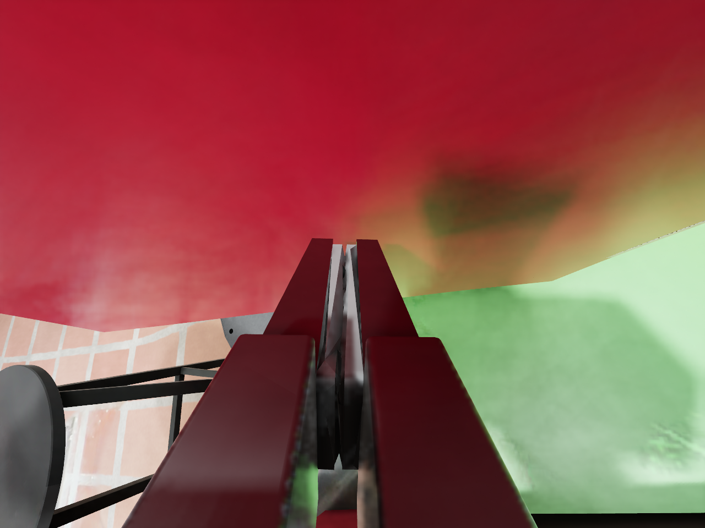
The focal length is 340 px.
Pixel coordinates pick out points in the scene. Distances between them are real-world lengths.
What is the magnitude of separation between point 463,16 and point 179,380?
1.143 meters

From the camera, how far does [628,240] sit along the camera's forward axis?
4.72 inches

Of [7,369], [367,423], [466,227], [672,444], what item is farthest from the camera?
[7,369]

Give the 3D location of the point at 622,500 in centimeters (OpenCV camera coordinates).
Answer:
(14.6, 12.8, 18.2)

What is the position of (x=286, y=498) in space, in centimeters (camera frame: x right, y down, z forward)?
(-0.4, 1.3, 1.9)

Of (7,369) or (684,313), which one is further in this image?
(7,369)

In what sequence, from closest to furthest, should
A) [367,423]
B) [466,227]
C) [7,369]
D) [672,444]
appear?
[367,423] < [466,227] < [672,444] < [7,369]

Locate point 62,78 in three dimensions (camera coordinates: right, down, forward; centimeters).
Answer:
(-3.1, -2.0, 3.6)

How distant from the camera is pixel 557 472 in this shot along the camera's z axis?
0.195 meters

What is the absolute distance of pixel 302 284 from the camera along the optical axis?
0.051m

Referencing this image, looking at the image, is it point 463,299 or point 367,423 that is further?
point 463,299

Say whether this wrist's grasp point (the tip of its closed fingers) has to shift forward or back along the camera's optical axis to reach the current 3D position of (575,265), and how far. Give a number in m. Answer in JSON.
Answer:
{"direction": "forward", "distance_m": 0.086}

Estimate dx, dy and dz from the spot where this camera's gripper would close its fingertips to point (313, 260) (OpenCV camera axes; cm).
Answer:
(-0.5, -0.3, -1.3)

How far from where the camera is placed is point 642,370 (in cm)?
19.1

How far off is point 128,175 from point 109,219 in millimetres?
19

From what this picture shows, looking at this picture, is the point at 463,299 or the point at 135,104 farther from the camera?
the point at 463,299

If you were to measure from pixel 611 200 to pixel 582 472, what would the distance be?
0.189 m

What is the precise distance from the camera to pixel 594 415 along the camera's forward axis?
195 mm

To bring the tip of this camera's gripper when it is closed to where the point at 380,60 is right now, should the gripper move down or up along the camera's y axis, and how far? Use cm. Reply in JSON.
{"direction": "up", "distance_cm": 2.4}

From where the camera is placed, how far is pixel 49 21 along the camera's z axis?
30mm

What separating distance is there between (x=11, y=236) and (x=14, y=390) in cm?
69.8

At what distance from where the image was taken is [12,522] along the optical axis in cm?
45.3

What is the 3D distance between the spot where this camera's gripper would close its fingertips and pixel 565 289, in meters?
0.202

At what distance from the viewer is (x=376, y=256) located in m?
0.062

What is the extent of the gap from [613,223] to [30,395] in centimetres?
73.9

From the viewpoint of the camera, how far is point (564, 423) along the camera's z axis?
20.0 cm
